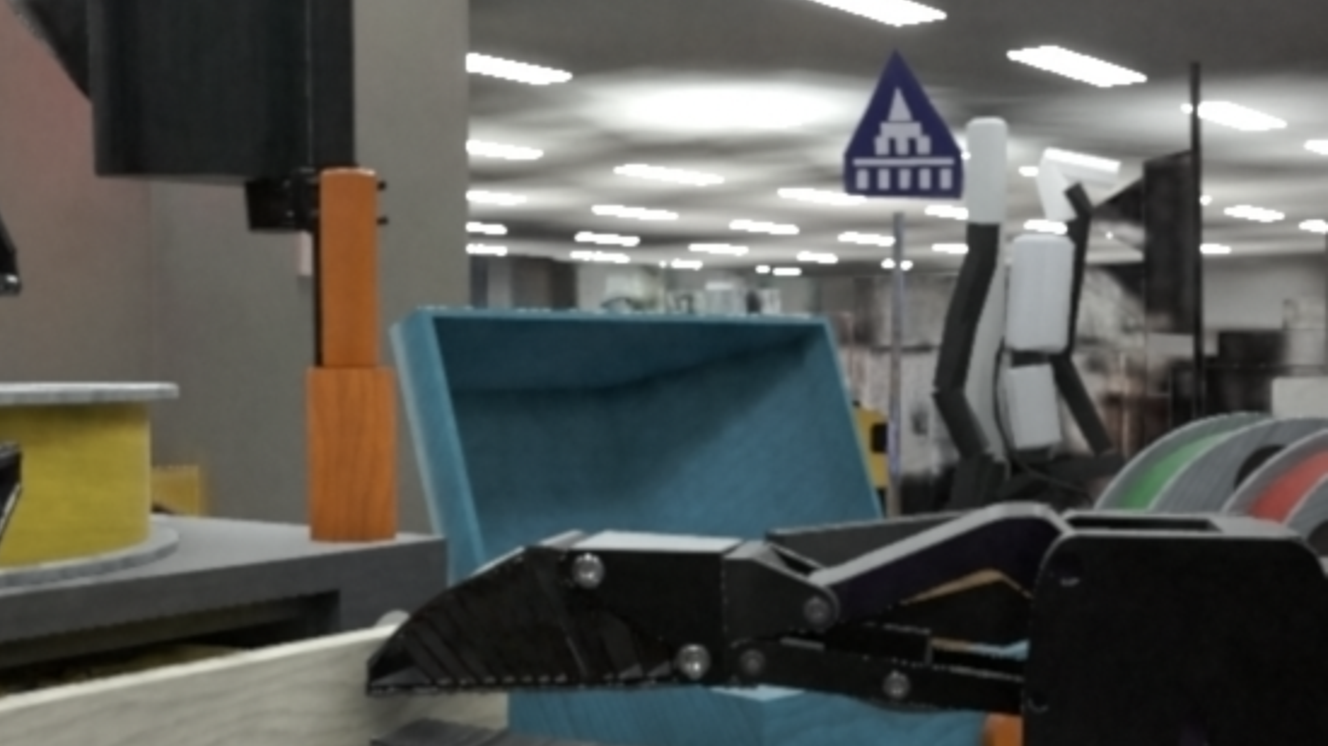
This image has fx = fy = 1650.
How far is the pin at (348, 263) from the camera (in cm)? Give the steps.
Actual span ≈ 5.0 cm
Endpoints: (347, 169), (351, 369)
Span in pixels = √((351 − 347)² + (369 − 169)²) = 200 px
Distance from the camera = focal length × actual span ÷ span in pixels = 1650 × 5.0 ÷ 200 = 41.2 cm
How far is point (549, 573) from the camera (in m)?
0.32
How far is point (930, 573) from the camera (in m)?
0.29
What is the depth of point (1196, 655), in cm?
26.0
